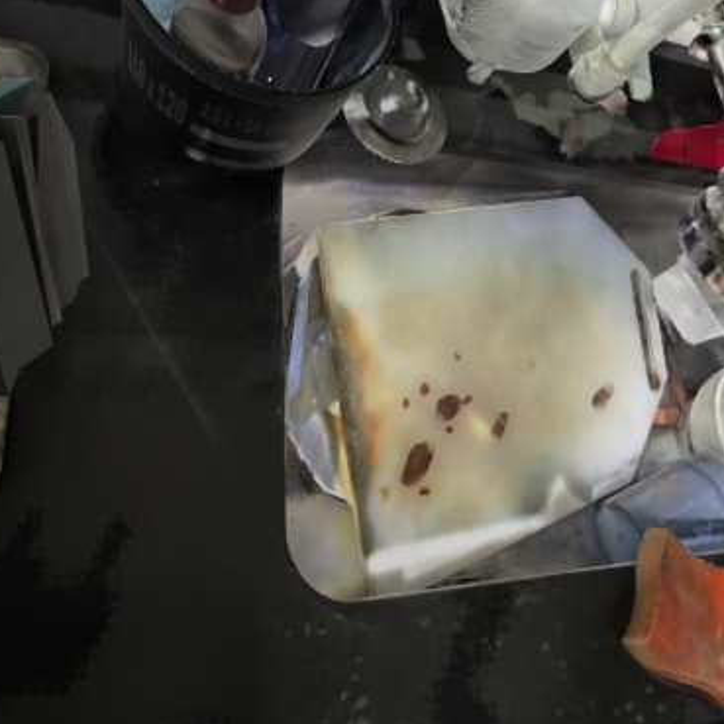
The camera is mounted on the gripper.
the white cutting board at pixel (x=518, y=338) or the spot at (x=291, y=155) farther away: the white cutting board at pixel (x=518, y=338)
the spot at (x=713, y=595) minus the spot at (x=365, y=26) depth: 7.3 centimetres
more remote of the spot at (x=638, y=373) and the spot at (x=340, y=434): the spot at (x=638, y=373)
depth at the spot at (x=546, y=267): 62.1 centimetres
